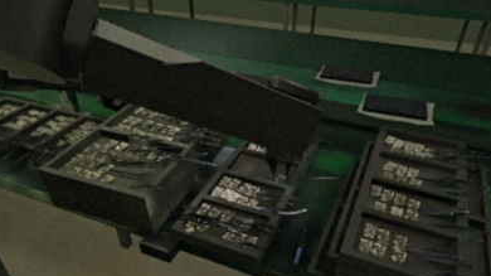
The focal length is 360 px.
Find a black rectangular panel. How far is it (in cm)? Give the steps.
Position in the image: (394, 111)
Edges: (361, 103), (432, 115)
Span in the image = √((432 - 361)² + (115 - 103)²) = 72 px
Actual span ≈ 26.7 cm
Distance from the camera = focal length × actual span / span in the image = 360 × 26.7 / 72 = 133.5 cm
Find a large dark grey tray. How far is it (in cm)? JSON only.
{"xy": [126, 207], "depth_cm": 83.6}
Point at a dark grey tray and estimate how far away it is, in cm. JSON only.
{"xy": [243, 160], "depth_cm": 107.2}
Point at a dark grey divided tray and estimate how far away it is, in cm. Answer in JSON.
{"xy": [47, 110], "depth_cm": 123.7}
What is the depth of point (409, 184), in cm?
80.0
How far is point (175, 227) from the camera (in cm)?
84.0
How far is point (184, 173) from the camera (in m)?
0.941
